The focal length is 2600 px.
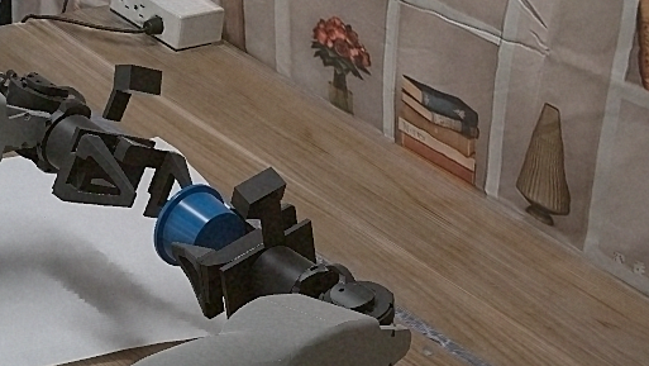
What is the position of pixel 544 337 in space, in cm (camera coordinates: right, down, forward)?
(22.2, 15.6, 262.9)

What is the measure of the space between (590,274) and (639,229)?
0.08 meters

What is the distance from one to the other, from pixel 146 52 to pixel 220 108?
0.16 metres

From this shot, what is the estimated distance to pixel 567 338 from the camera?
2.63 metres

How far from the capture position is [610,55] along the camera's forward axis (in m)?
2.71

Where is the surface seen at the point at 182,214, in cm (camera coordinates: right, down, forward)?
(-13.0, 2.9, 238.4)

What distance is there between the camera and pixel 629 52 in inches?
105.79

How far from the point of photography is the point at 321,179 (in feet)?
9.47

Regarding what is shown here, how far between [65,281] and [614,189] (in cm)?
58.8

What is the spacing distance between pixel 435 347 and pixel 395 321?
0.06 m

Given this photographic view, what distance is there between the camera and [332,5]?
300.0cm

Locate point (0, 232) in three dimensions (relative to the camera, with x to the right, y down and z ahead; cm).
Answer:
(-33.3, 5.1, 268.3)

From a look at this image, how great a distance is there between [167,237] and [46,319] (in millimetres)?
209

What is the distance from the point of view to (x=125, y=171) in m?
2.52

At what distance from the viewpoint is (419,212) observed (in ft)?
9.33

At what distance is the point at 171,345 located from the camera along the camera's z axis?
2.52 metres

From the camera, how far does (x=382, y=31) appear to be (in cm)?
294.7

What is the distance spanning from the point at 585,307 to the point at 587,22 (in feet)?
0.97
